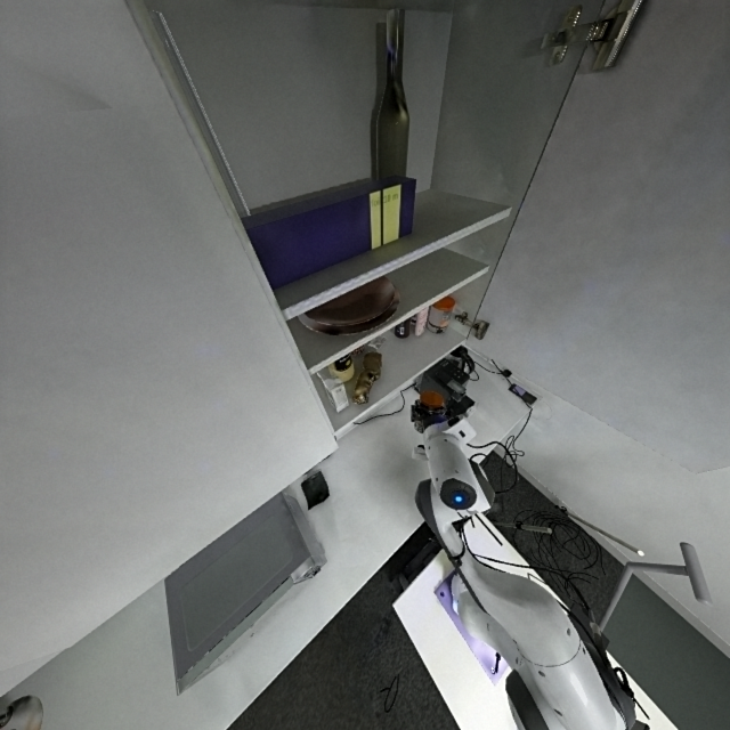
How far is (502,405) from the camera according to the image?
134.3cm

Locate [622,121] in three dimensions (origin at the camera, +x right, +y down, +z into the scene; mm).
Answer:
(393, -372, 335)

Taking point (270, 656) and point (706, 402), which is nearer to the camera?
point (706, 402)

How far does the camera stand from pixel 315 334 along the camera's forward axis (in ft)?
1.534

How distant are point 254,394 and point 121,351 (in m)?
0.141

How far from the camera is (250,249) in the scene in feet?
0.736

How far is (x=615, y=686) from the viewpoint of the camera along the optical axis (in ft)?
1.296

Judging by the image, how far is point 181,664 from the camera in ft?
2.075

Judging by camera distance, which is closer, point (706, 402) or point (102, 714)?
point (706, 402)

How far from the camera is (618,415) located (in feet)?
1.837

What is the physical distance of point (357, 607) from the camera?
4.815 feet

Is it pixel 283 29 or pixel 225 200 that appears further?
pixel 283 29

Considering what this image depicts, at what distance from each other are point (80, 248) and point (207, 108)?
1.117ft

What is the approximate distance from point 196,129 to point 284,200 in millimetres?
316

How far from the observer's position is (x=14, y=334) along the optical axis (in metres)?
0.146

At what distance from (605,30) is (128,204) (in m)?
0.626

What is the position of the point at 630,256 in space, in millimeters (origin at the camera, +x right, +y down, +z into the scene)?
(486, -200, 402)
